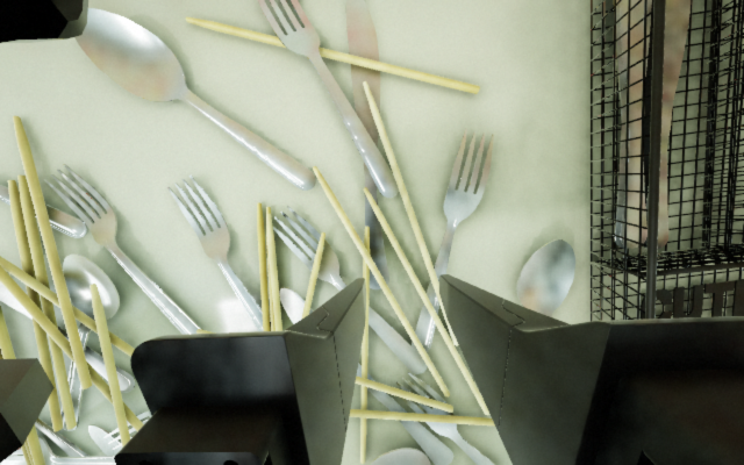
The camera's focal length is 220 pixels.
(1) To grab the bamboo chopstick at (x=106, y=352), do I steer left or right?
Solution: left
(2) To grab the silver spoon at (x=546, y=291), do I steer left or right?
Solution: right
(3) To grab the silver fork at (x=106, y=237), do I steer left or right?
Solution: left
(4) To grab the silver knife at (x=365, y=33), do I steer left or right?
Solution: left
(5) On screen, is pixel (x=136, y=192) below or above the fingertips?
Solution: above
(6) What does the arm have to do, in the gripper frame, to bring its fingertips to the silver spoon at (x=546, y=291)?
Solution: right by 12.0 cm, then down by 3.4 cm, then forward by 5.8 cm
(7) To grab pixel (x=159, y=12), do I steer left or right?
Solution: left
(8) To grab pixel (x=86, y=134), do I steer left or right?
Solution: left
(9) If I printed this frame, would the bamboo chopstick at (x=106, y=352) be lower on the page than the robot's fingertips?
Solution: yes
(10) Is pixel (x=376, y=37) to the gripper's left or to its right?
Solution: left
